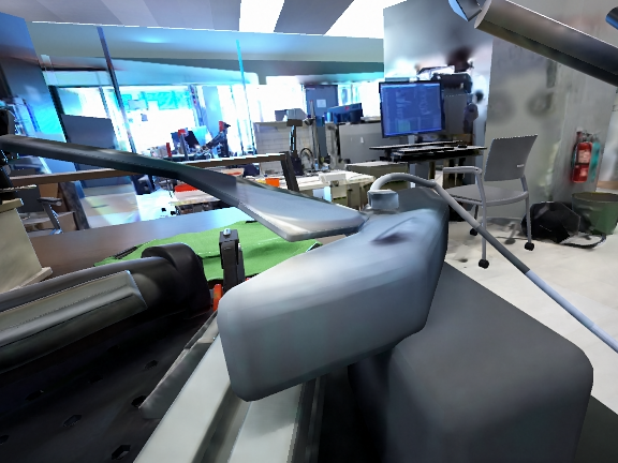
farther from viewpoint the dark elongated cylinder at (129,290) vs the point at (603,401) - the point at (603,401)
the point at (374,198) camera depth - 4 inches
depth reading for the point at (96,258) - 21 inches
depth order the point at (41,405) vs the point at (436,405) - farther - the point at (41,405)
